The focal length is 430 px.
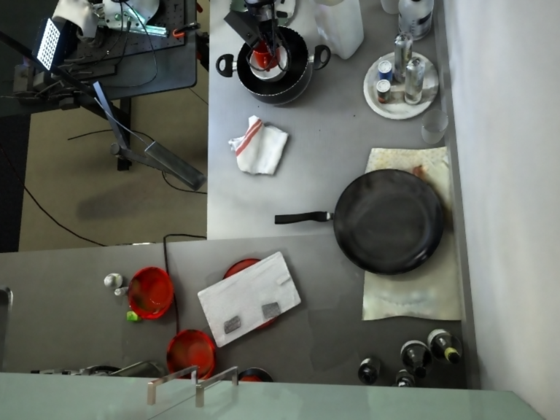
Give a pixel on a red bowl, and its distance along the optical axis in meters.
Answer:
(157, 286), 1.478 meters

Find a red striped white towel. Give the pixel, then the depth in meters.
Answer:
[255,154], 1.447 meters

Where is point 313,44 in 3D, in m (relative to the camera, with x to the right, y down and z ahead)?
(0.117, -0.570, 1.489)

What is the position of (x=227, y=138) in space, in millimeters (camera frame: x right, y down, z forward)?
(-182, -251, 1511)

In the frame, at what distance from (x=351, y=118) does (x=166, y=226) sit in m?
1.497

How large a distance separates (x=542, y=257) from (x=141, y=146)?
247.4 centimetres

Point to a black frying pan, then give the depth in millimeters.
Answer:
[391,241], 1301 millimeters

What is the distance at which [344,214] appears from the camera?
52.75 inches

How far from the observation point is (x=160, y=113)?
2.687 metres

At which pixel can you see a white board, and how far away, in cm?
[257,303], 134.8 cm

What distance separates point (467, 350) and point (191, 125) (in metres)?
1.998

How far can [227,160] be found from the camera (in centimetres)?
149.7

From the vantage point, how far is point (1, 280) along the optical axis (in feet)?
5.429

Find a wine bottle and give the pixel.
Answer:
[441, 343]

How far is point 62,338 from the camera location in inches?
60.74

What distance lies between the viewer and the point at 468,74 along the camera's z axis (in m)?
0.983

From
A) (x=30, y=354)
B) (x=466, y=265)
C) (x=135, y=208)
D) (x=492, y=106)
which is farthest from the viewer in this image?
(x=135, y=208)

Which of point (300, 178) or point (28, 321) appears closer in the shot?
point (300, 178)

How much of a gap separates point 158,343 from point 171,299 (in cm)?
17.3

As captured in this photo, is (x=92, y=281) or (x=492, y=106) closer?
(x=492, y=106)

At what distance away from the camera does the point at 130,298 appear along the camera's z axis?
1437mm

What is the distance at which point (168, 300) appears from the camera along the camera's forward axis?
56.86 inches
